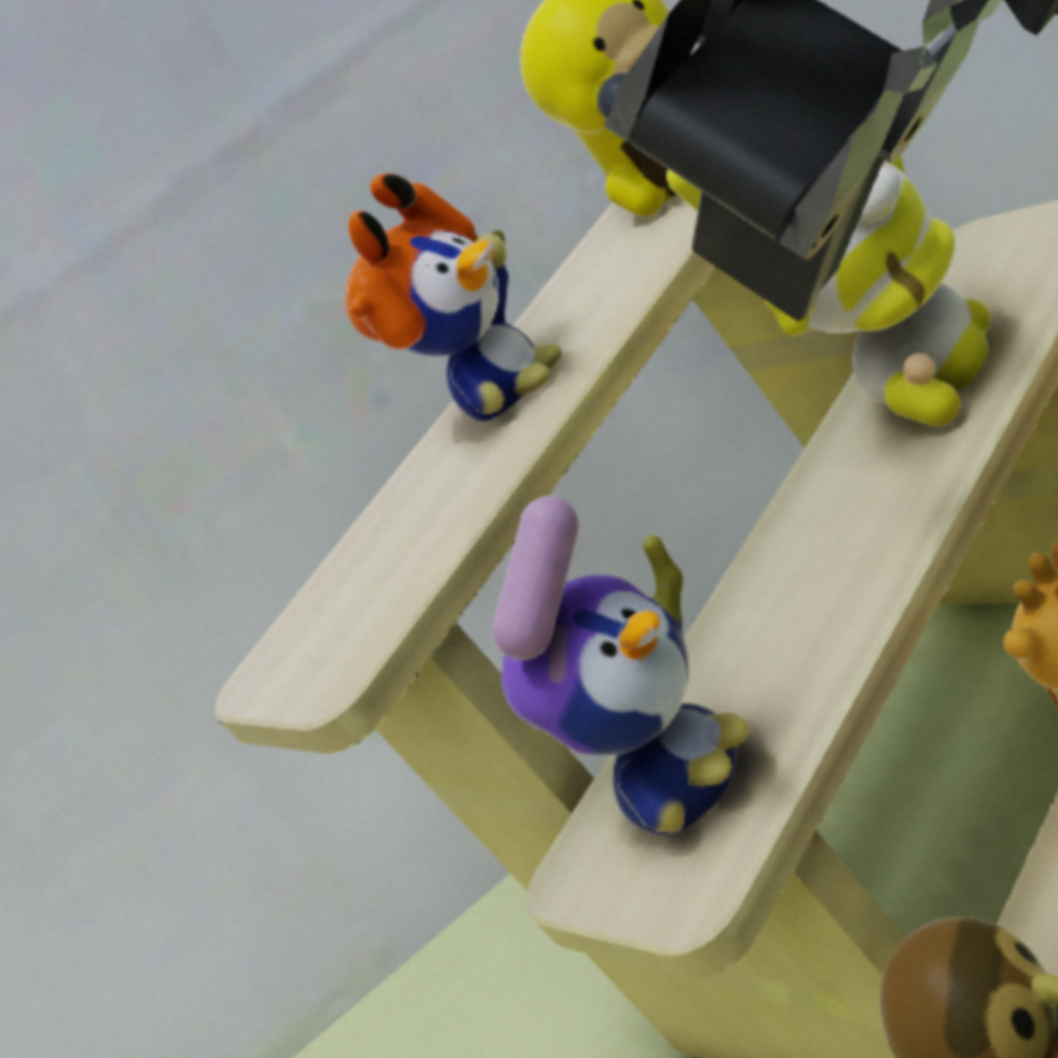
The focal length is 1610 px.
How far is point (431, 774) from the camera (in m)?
0.34
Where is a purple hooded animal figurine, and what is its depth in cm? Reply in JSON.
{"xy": [574, 641], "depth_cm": 27.1}
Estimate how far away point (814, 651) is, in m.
0.30
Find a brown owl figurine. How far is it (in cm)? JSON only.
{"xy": [945, 1010], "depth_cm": 22.9}
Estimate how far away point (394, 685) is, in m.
0.29
